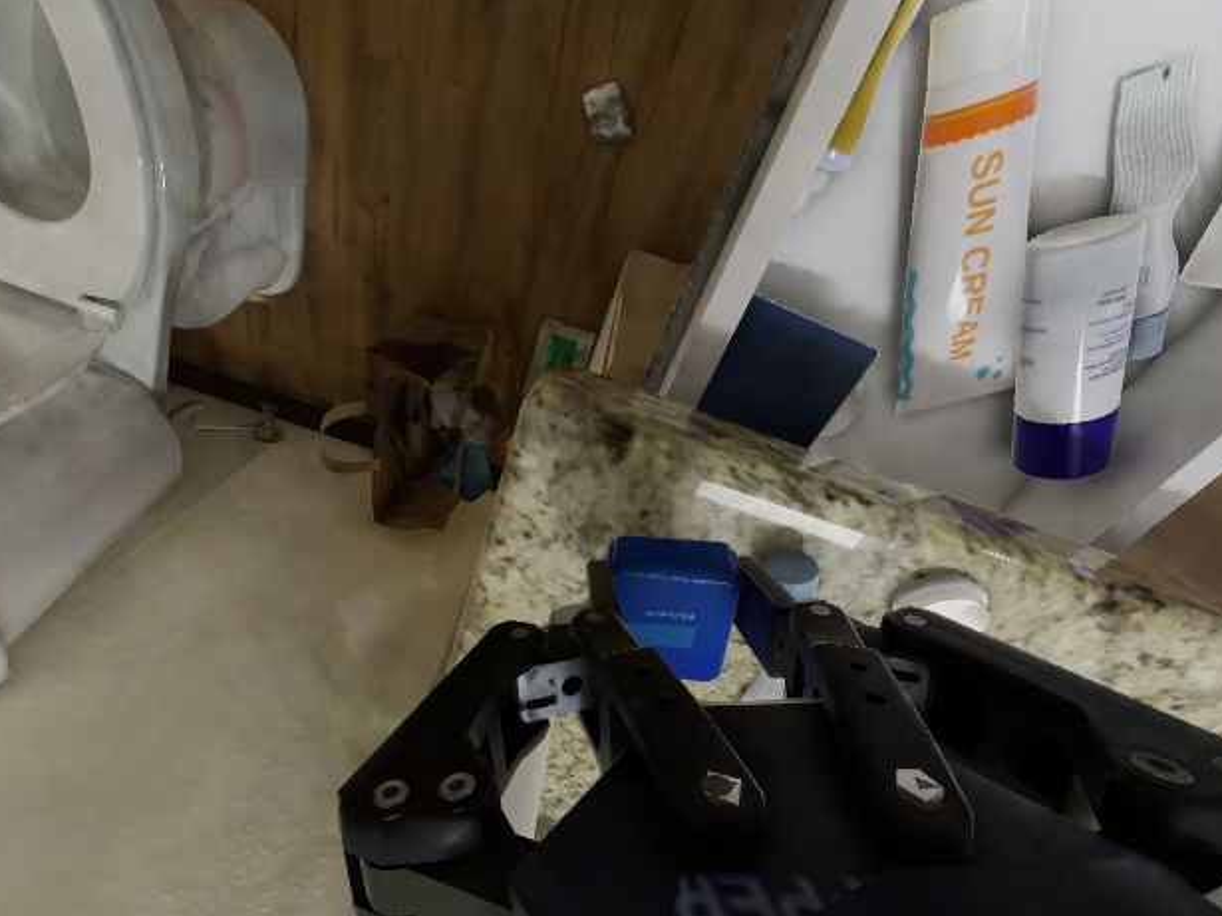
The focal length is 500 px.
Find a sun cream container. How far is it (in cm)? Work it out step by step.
Pixel: (988, 257)
Endpoints: (954, 401), (982, 73)
Span in pixels = sqrt((982 - 954)**2 + (401 - 73)**2) = 329 px
True span ~ 14.1 cm
Distance from the camera = focal length * true span / span in pixels = 500 * 14.1 / 329 = 21.4 cm
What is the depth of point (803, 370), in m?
0.246
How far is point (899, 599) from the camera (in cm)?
20.2
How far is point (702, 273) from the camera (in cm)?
23.8
